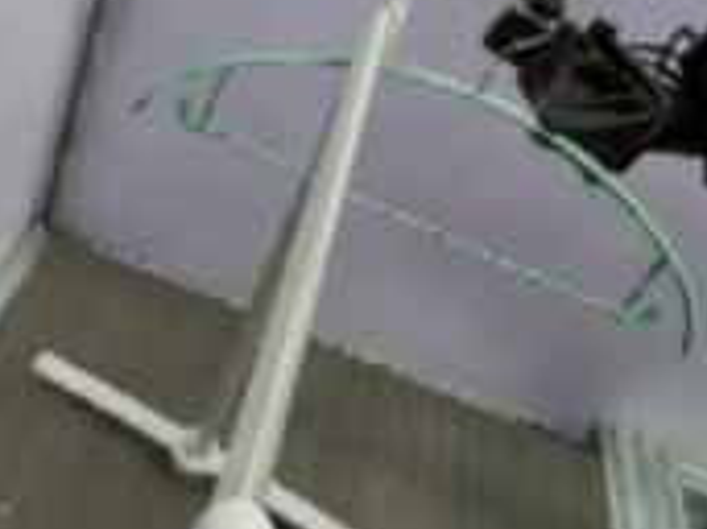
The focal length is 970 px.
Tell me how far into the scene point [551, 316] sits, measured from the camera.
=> 1.24 metres.
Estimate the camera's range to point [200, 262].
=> 1.26 metres.
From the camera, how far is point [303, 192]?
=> 0.77 metres.
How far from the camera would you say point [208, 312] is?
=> 1.19 metres.
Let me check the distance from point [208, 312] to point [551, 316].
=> 0.40 metres.
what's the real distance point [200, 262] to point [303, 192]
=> 0.51 metres.
